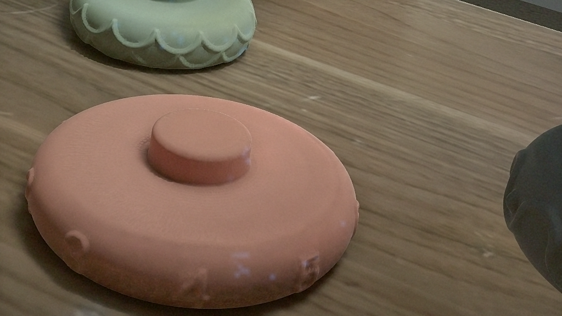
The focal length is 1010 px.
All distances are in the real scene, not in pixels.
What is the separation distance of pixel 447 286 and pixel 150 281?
7.9cm

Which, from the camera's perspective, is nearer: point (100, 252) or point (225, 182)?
point (100, 252)

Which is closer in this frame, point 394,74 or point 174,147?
point 174,147

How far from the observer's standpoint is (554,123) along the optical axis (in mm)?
354

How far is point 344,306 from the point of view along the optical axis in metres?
0.247

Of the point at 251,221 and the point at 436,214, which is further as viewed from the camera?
the point at 436,214

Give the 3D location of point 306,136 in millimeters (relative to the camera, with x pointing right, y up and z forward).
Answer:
(7, 6, 283)

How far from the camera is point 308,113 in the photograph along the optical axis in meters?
0.333

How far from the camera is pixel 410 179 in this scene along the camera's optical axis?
30.6 centimetres

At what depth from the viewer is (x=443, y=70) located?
0.380 m

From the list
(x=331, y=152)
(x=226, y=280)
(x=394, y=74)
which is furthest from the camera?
(x=394, y=74)

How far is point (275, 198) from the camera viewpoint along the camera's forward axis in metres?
0.252

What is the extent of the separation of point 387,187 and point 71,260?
0.103m

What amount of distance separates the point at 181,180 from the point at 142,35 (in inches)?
3.89

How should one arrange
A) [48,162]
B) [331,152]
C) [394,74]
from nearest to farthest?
[48,162], [331,152], [394,74]

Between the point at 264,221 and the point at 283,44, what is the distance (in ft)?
0.486

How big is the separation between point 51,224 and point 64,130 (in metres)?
0.035

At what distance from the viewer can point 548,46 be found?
417 mm

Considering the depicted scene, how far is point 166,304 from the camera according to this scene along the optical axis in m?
0.234

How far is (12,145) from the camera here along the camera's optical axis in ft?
0.946

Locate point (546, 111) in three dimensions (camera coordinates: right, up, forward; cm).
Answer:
(9.5, 1.7, 36.2)

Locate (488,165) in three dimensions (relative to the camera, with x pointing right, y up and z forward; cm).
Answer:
(6.6, -0.3, 32.0)

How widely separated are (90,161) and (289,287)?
0.060 m
